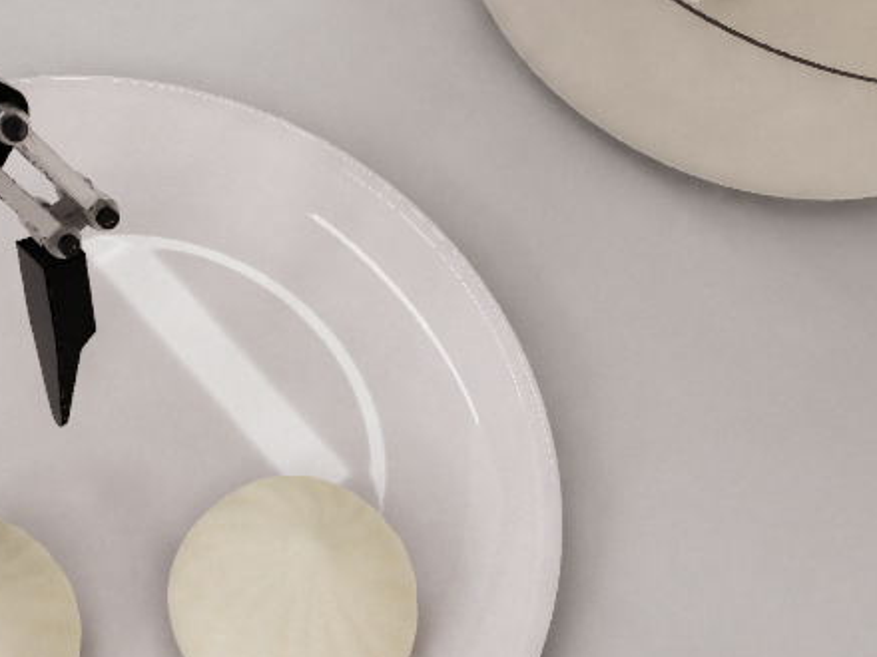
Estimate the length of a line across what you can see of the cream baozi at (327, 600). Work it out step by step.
True size ≈ 8.0 cm
Opposite edges: (167, 600), (416, 600)
Size in pixels = 416 − 167 = 249 px
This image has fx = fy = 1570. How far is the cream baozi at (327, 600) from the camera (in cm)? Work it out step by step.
Distance = focal length × true size / size in pixels = 1570 × 8.0 / 249 = 50.4 cm
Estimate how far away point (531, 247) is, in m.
0.646
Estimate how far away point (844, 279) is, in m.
0.666
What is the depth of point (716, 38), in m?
0.607
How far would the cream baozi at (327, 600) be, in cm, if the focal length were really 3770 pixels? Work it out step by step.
Distance = focal length × true size / size in pixels = 3770 × 8.0 / 249 = 121.1 cm
